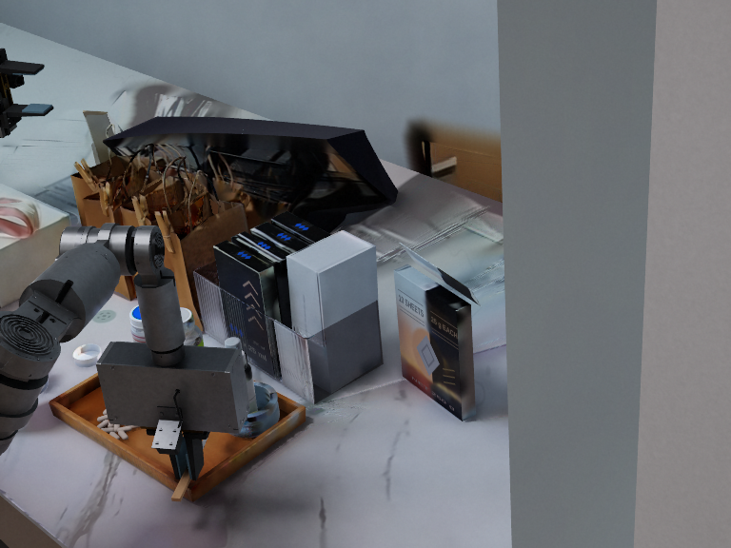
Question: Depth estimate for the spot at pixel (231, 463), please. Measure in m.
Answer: 1.45 m or so.

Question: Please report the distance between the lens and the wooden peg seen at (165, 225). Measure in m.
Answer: Close to 1.67 m.

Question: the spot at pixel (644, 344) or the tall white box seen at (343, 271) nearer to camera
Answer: Looks like the spot at pixel (644, 344).

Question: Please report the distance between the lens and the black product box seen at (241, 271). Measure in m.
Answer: I'd estimate 1.57 m.

